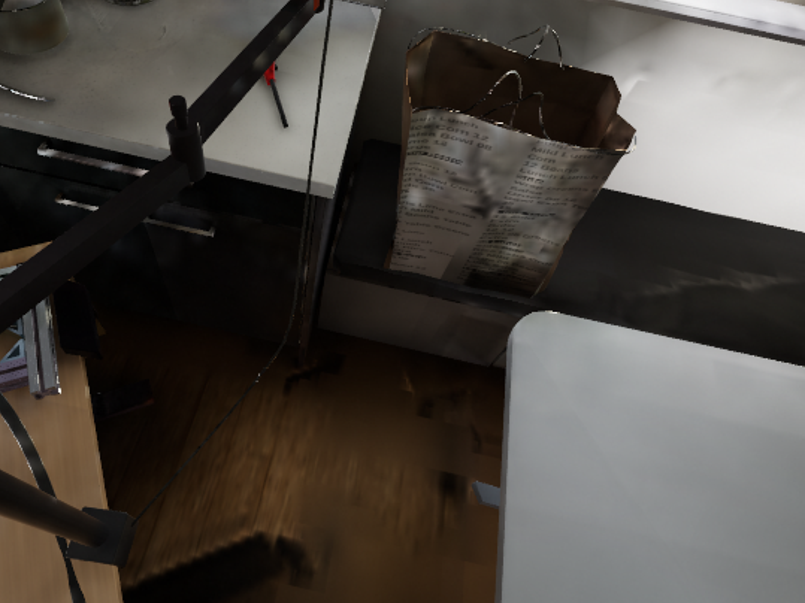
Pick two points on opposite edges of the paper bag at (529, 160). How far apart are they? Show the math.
Physical span ≈ 41.6 cm
Endpoints: (401, 148), (613, 169)
Span in pixels = √((613 − 401)² + (169 − 148)²) = 213 px
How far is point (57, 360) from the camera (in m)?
0.910
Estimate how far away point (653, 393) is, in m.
0.999
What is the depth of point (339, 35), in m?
1.224
